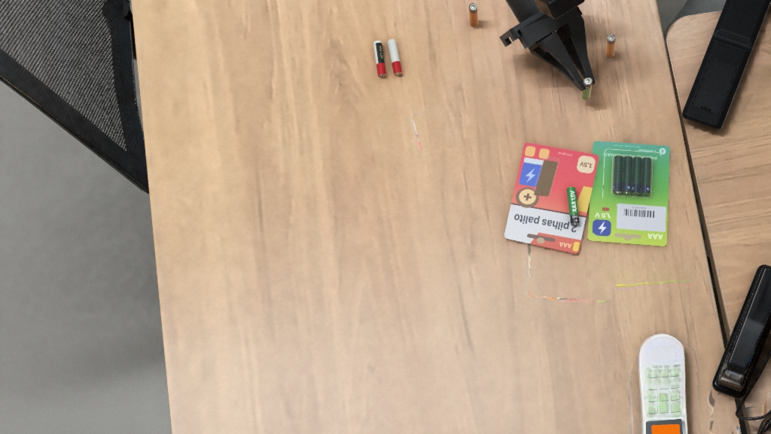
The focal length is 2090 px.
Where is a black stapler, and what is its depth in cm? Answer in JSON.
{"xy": [743, 363], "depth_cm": 224.1}
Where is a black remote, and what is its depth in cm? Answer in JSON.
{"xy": [732, 30], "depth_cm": 240.8}
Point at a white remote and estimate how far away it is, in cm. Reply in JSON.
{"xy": [665, 392], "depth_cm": 225.9}
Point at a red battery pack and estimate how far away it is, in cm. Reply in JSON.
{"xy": [529, 221], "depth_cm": 235.6}
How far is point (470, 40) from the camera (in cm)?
244.5
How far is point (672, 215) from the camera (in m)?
2.353
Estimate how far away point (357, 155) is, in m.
2.402
